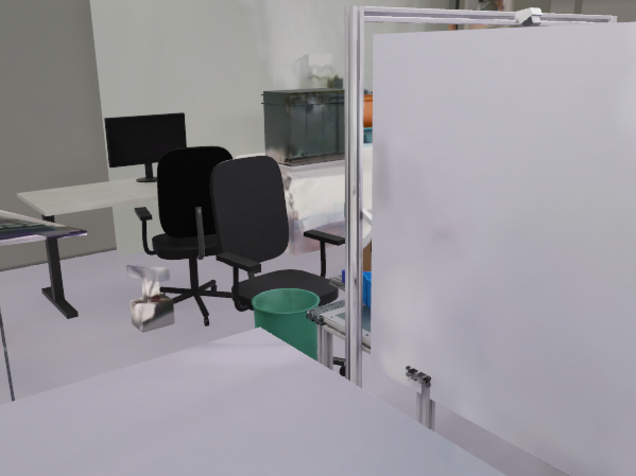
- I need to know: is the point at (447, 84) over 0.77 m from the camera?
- yes
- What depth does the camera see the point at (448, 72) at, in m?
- Somewhere near 1.56 m.
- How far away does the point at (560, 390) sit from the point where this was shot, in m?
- Around 1.46 m.
